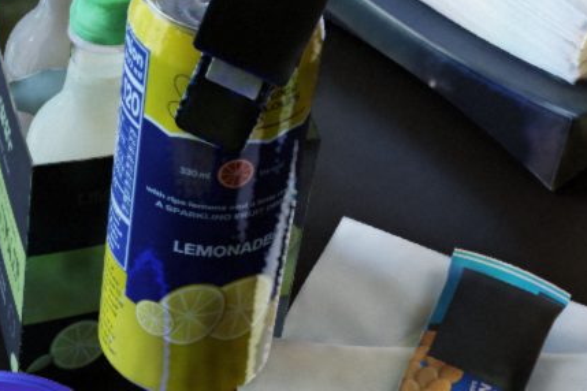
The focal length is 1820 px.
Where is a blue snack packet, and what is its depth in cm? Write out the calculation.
Pixel: (520, 309)
Edges: (429, 317), (537, 361)
Size in pixels = √((537 - 429)² + (361 - 317)²) = 117 px
Physical size ≈ 4.6 cm
Depth = focal length · physical size / size in pixels = 1820 · 4.6 / 117 = 71.6 cm
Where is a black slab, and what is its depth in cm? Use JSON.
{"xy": [553, 129], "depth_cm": 83.5}
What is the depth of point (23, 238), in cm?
65.9
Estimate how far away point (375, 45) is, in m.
0.909
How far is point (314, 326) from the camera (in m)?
0.748
